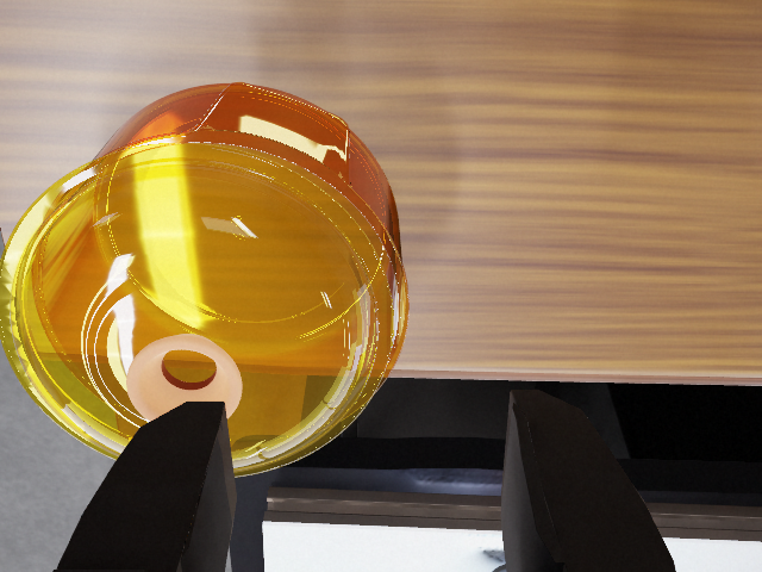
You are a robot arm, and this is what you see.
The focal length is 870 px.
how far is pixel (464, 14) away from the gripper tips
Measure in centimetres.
Approximately 10.6 cm.
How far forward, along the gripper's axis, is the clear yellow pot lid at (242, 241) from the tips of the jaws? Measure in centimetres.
About 4.2 cm, forward only.
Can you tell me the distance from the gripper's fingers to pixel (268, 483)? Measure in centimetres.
Pixel (268, 483) is 19.9 cm away.
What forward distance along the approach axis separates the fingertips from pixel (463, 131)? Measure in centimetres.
About 9.2 cm along the axis.
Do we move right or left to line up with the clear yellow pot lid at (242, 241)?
I'm going with left.
